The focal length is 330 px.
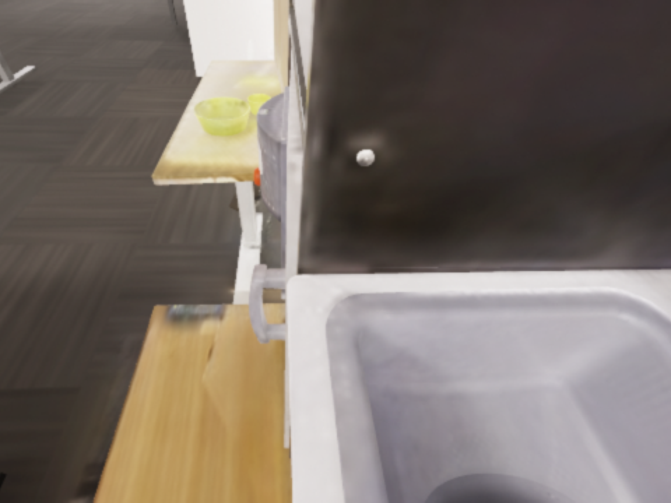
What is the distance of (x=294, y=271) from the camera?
21.1 centimetres

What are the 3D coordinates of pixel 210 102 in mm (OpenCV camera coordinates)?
(-267, -319, 683)

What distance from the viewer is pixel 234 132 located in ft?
2.14

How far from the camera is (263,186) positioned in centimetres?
30.0

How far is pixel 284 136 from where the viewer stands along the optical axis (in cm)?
24.3

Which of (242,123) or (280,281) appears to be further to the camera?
(242,123)

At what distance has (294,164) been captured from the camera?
155 mm

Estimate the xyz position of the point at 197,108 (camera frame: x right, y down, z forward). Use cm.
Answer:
(-28.4, -29.7, 65.6)

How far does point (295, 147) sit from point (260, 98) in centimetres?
67.9

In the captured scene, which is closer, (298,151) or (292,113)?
(298,151)

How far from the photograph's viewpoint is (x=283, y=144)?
23.9 centimetres

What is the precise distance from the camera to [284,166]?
0.25 metres

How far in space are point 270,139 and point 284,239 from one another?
3.74 inches

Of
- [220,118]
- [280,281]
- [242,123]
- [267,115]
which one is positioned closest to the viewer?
[280,281]

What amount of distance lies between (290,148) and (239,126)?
563 mm

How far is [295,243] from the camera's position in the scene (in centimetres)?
19.3

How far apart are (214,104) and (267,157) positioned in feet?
1.73
